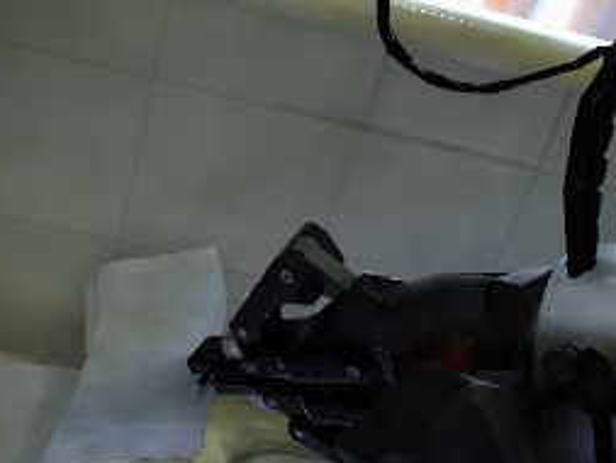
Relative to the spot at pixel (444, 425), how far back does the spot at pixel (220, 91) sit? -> 10.8 inches
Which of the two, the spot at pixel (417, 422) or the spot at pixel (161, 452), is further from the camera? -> The spot at pixel (161, 452)
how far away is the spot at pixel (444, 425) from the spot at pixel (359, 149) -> 12.3 inches
